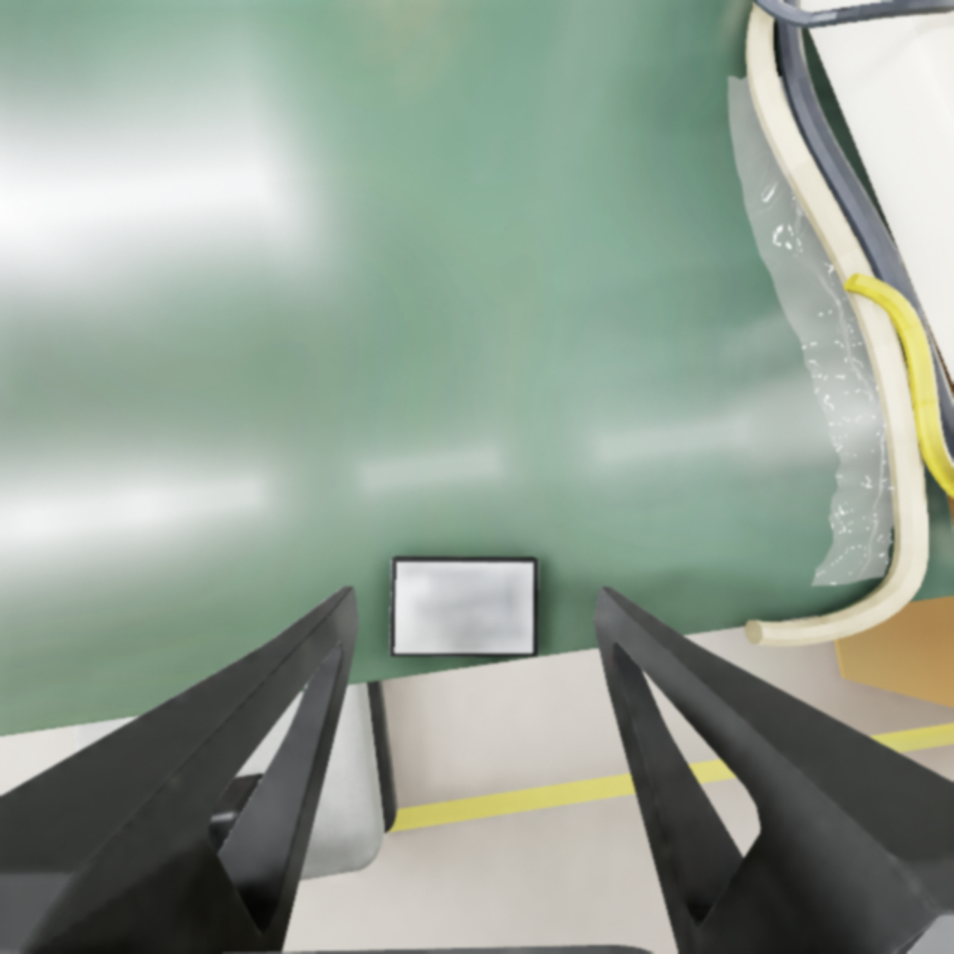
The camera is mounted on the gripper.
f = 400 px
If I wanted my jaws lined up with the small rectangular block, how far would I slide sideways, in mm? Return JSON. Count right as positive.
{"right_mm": -9}
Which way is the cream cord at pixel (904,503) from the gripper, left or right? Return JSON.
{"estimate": "right"}
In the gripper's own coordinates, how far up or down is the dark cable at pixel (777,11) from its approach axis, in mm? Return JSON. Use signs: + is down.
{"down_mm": -165}
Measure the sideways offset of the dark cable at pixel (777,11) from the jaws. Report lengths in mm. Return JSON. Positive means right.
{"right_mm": 102}
